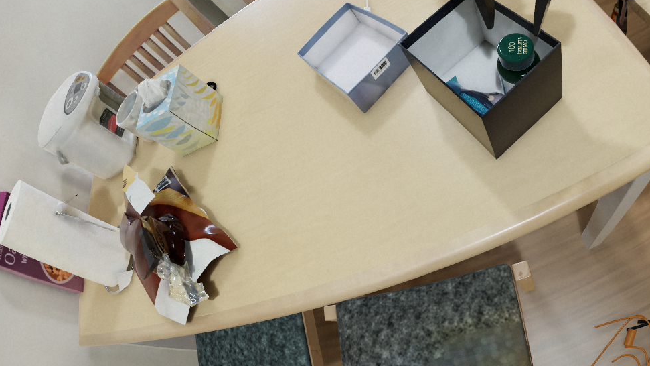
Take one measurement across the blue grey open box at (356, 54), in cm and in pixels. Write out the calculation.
True span ~ 13.2 cm
Opposite edges: (329, 84), (388, 21)
Span in the image = sqrt((388 - 329)**2 + (84 - 21)**2) = 86 px
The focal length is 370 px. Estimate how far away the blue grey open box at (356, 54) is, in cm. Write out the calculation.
Distance = focal length * true span / span in the image = 370 * 13.2 / 86 = 56.8 cm
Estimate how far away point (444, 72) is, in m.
0.51
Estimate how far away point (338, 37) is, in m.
0.64
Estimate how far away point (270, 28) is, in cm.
79.5
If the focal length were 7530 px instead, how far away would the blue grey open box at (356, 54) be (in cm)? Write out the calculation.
Distance = focal length * true span / span in the image = 7530 * 13.2 / 86 = 1155.8 cm
